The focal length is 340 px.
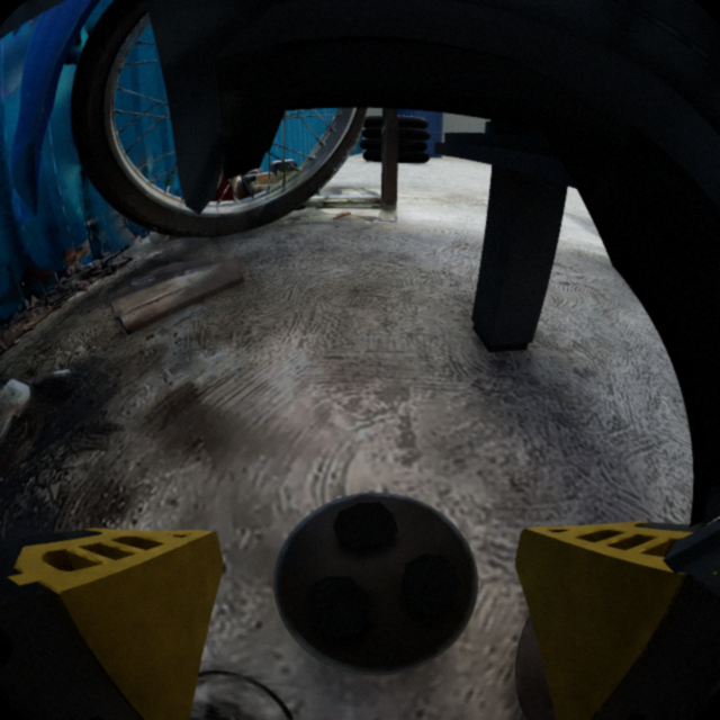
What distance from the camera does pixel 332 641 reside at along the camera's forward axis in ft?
0.208

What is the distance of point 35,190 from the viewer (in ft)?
0.849

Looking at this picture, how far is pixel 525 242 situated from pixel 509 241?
13 mm

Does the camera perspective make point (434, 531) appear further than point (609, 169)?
Yes

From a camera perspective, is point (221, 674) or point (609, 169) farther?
point (221, 674)

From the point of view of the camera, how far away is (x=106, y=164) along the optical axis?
1.058ft

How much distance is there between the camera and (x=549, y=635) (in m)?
0.055

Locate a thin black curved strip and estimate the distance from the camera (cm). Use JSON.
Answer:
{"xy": [289, 716], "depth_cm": 7.5}

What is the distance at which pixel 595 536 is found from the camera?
6.3cm

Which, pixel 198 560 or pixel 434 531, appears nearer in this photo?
pixel 198 560

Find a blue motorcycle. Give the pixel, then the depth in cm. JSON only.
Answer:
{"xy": [92, 105], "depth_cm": 24.6}

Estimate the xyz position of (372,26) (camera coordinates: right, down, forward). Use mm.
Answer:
(1, -17, 11)

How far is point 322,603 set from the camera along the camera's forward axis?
69 mm

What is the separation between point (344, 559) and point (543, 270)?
234 mm

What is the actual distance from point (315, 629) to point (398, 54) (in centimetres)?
10.5

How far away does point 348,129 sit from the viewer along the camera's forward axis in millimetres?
539

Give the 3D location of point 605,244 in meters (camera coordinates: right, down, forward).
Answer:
(0.012, -0.006, 0.013)

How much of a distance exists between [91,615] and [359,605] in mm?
60

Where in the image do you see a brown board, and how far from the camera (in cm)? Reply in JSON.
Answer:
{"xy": [128, 298], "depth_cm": 35.2}

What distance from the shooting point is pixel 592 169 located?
1.4cm
